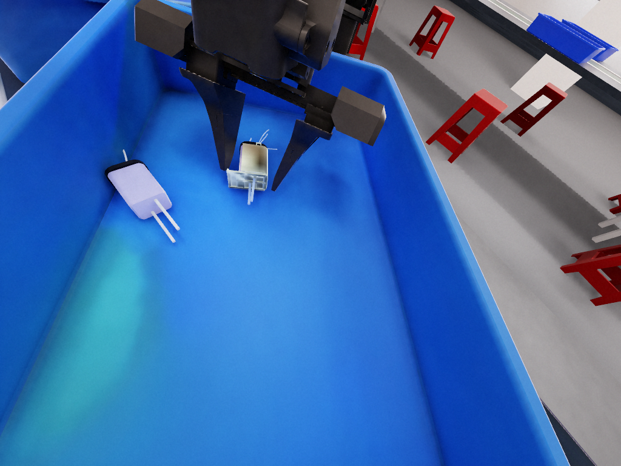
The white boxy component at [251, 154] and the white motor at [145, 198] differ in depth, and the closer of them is the white motor.
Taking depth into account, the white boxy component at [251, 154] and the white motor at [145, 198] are 99 mm apart.
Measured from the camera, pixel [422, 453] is 152 mm away.
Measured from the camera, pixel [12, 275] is 108 mm away.
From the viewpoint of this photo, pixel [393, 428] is 155 mm away.
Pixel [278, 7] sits 88 mm from the camera.
